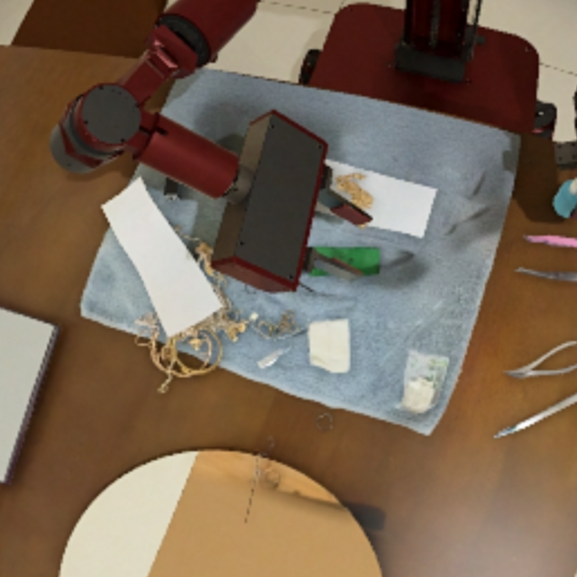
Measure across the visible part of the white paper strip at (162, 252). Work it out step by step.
Real size ≈ 6.8 cm
Edges: (137, 268), (181, 242)
Apparent size = √((181 − 137)² + (268 − 242)²) = 51 px
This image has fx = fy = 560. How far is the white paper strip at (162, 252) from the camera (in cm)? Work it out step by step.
Depth = focal length × real size / apparent size = 560 × 6.8 / 51 = 74.7 cm
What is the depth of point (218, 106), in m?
0.812
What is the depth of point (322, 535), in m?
0.541
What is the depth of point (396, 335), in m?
0.618
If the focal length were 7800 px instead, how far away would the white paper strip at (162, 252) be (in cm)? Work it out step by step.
Depth = focal length × real size / apparent size = 7800 × 6.8 / 51 = 1040.0 cm
